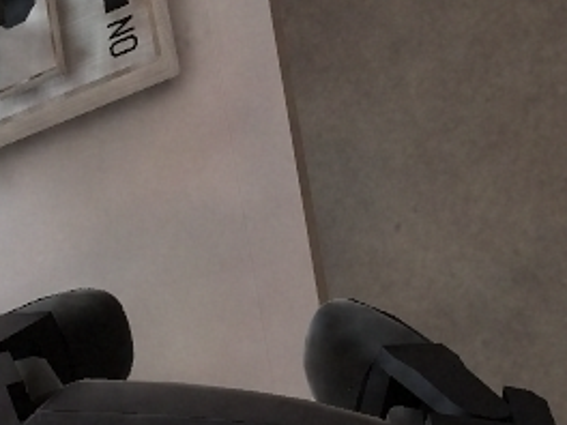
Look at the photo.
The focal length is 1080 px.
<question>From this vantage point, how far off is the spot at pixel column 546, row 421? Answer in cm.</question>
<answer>18.0</answer>
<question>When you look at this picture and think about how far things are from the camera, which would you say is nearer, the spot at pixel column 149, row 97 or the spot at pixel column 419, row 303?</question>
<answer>spot at pixel column 149, row 97</answer>
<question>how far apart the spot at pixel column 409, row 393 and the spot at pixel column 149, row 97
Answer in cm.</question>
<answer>31.4</answer>
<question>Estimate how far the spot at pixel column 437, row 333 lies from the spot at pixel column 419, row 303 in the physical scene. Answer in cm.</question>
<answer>3.8</answer>
